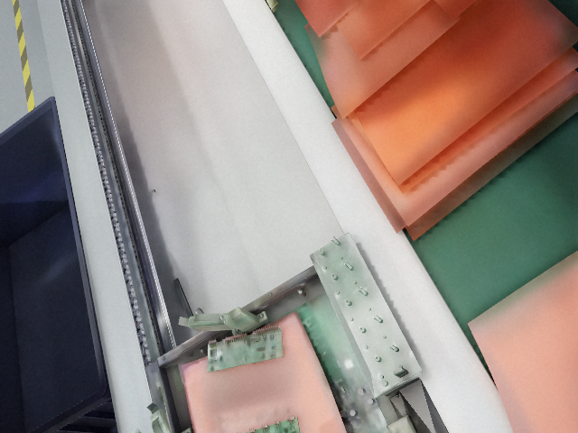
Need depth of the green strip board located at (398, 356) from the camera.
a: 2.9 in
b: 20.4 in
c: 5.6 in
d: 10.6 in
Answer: b
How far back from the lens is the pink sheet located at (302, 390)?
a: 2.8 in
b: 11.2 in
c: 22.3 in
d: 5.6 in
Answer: c
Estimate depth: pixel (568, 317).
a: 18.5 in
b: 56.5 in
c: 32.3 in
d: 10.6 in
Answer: a
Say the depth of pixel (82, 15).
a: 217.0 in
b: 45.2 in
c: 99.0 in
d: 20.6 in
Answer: b
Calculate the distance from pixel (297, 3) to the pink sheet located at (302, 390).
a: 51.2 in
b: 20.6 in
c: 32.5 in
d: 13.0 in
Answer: b
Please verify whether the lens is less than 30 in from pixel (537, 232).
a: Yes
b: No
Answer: a
